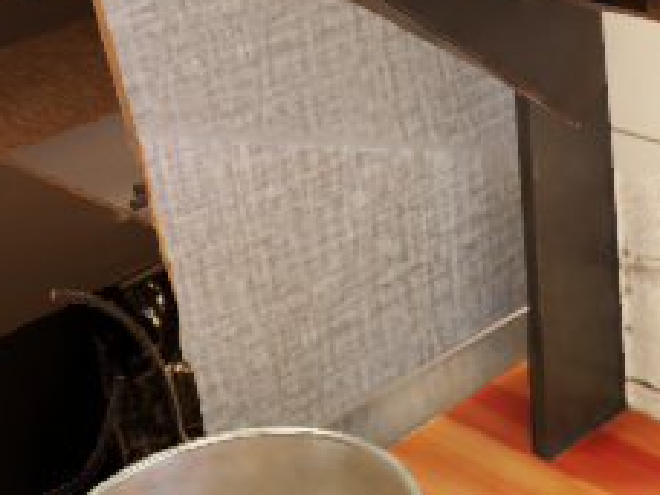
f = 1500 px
Pixel 363,343 sits 24.2 in from the camera.
Taking depth into account, pixel 363,343 and pixel 238,149 are 4.2 in apart.
As far as I can tell, pixel 209,189 is 21.6 in from the camera.
The Euclidean distance from pixel 421,453 to pixel 299,279 measures 3.2 in.
Measured from the camera, pixel 421,453 is 22.7 in away.
Along the camera's viewing axis, pixel 612,487 is 21.1 in out.
The vector from pixel 209,189 to pixel 227,369 has a length of 2.7 in.
